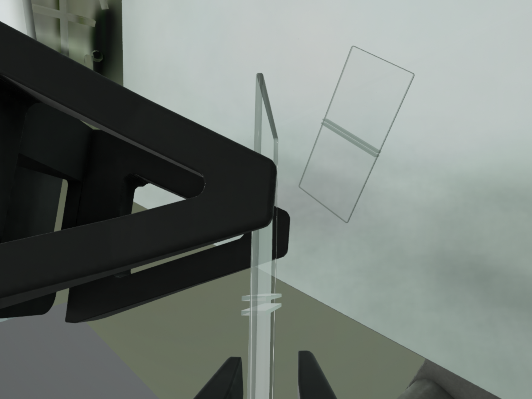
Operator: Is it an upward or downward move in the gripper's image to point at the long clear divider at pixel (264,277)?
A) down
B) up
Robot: B
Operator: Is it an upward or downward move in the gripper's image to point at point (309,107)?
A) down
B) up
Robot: B
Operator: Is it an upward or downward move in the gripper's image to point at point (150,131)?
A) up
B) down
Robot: A
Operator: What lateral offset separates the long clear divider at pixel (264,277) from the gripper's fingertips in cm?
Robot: left 0.3 centimeters
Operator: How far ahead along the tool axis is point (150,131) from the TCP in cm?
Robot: 1.0 centimeters
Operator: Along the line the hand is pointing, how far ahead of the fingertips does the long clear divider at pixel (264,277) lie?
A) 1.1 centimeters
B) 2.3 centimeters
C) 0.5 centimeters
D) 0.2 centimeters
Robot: B
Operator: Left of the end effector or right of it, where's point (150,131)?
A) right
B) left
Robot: B
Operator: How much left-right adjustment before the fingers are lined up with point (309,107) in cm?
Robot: right 1.4 centimeters
